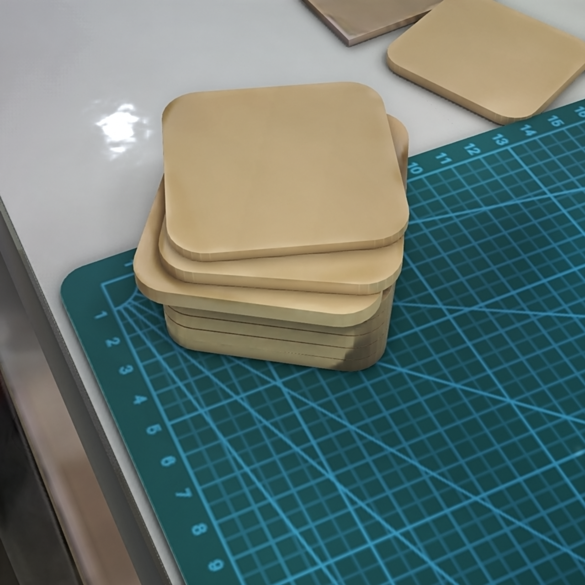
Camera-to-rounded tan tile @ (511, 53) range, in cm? 37.2 centimeters
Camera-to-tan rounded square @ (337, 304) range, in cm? 26.5 centimeters
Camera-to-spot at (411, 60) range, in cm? 37.0 centimeters
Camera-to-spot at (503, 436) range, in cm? 27.7 centimeters
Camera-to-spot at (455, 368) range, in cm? 29.0 centimeters
